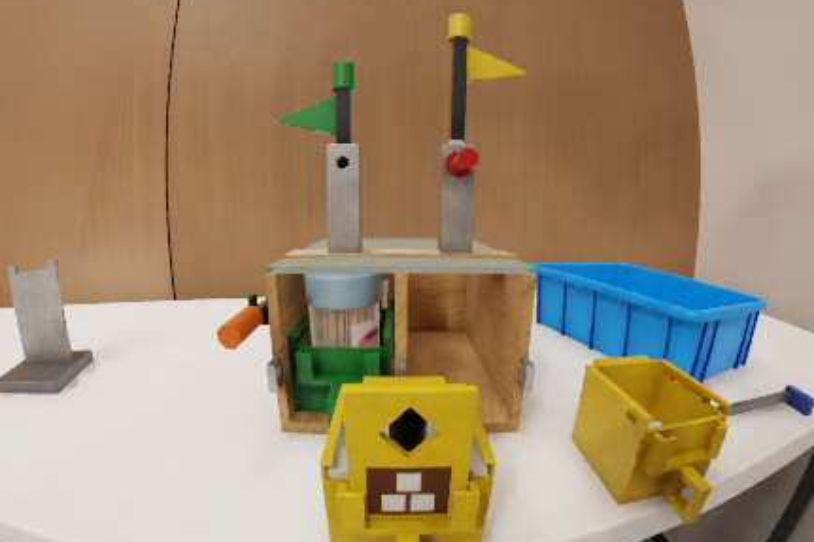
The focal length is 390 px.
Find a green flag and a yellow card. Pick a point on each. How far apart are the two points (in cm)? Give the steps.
Green flag: at (333, 112), depth ≈ 22.6 cm
Yellow card: at (374, 465), depth ≈ 12.0 cm
Gap in the image plane ≈ 17.7 cm
Depth gap = 22.6 − 12.0 = 10.6 cm
Total distance = √(gap in the image plane² + depth gap²) = √(17.7² + 10.6²) = 20.6 cm
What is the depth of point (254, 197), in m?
0.551
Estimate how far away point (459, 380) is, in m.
0.281
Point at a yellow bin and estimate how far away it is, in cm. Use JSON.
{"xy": [667, 391], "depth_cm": 19.2}
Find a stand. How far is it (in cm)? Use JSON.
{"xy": [42, 301], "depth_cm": 26.5}
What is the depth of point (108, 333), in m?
0.405
